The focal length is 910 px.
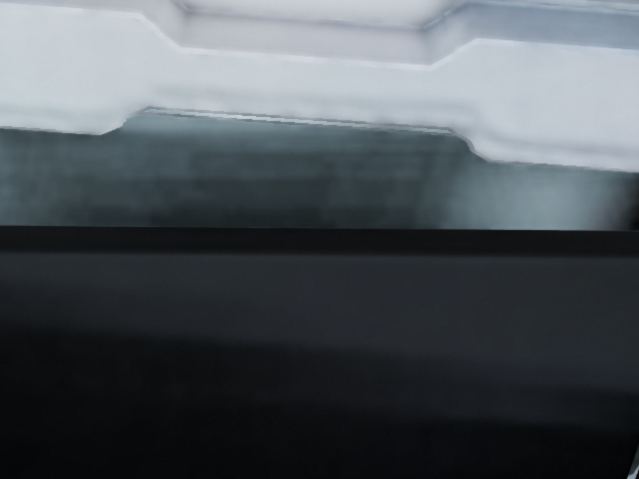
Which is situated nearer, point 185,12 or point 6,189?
point 185,12

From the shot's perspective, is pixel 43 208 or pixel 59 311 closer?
pixel 59 311

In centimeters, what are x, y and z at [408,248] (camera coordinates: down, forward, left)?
(0.1, 7.9, -0.8)

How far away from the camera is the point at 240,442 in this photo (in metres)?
0.090

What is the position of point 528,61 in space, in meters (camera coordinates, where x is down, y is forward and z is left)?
(-0.015, 0.081, -0.018)

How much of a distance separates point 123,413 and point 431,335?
0.101ft

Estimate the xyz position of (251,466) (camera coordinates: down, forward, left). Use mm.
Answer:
(23, 92, 7)

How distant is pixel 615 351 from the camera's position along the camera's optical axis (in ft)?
0.279

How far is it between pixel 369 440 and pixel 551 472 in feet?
0.064

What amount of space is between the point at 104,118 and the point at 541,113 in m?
0.040

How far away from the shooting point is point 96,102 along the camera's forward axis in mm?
83

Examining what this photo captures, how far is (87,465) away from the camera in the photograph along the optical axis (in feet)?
0.300

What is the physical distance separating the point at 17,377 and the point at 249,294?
0.079ft

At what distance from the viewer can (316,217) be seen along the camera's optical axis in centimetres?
10.9

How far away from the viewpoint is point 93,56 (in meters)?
0.080

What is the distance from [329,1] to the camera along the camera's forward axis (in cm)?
8.3

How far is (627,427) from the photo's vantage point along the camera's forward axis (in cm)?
9.1

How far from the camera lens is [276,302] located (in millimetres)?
80

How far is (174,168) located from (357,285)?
3.3 centimetres
